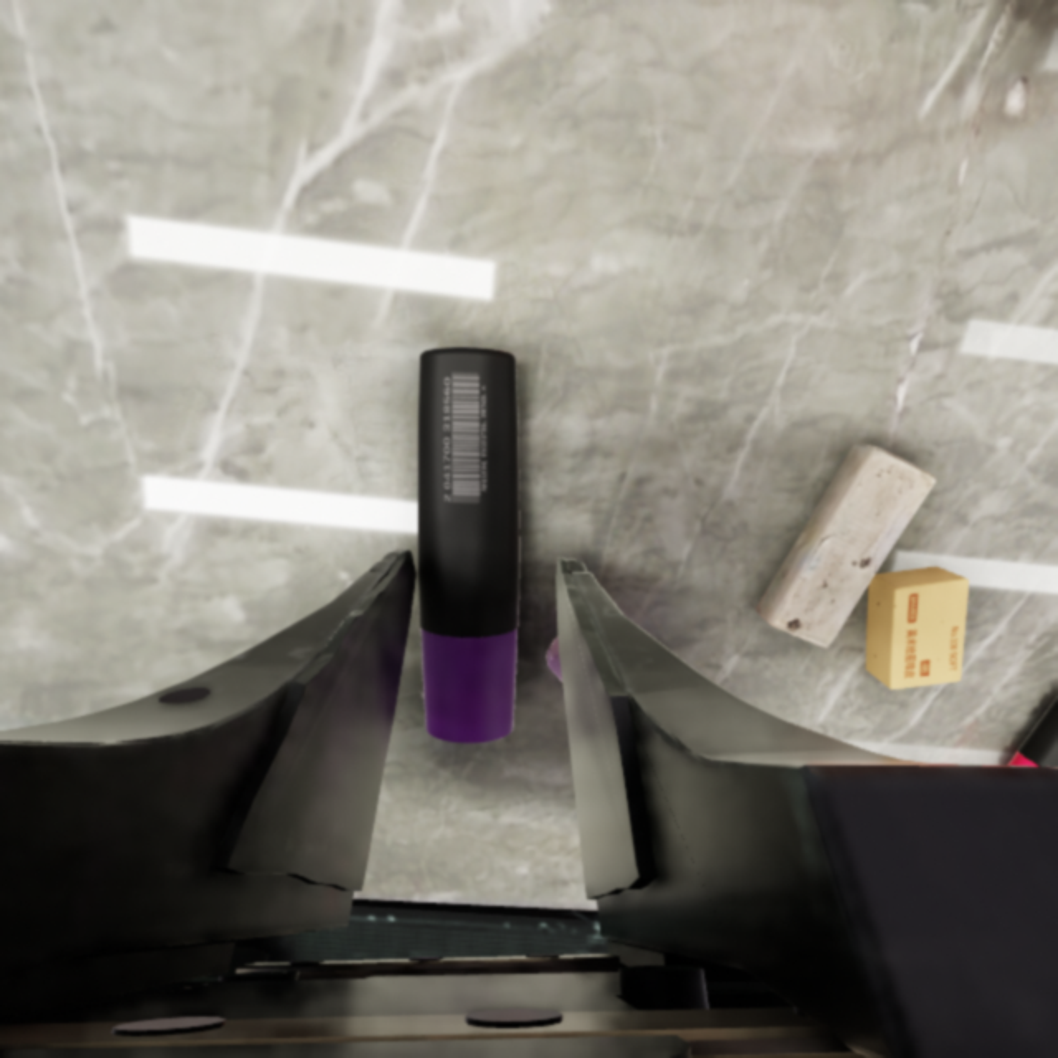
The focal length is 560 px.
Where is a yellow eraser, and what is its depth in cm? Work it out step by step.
Location: (919, 612)
Edge pixels: (917, 568), (917, 686)
Size in pixels = 686 - 568 = 118 px
Actual size: about 3.4 cm
Depth = focal length * actual size / size in pixels = 560 * 3.4 / 118 = 16.1 cm
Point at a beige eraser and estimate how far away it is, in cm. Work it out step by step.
Location: (875, 500)
Edge pixels: (791, 634), (898, 456)
Size in pixels = sqrt((898 - 791)^2 + (634 - 456)^2) = 208 px
Actual size: about 5.5 cm
Depth = focal length * actual size / size in pixels = 560 * 5.5 / 208 = 14.8 cm
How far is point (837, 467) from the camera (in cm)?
15.9
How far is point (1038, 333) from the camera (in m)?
0.152
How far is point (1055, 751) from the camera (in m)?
0.172
